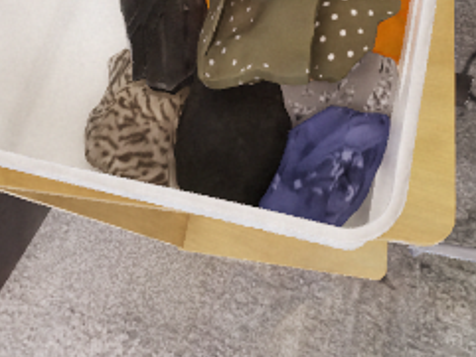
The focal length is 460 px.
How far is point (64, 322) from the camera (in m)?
1.062
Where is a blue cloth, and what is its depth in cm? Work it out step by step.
Pixel: (338, 137)
Edge pixels: (286, 145), (371, 181)
Span in the image = √((371 − 286)² + (181 − 145)²) = 92 px
Real span ≈ 6.4 cm
Depth = focal length × real span / span in the image = 460 × 6.4 / 92 = 32.0 cm
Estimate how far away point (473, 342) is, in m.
0.910
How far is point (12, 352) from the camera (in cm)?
105.8
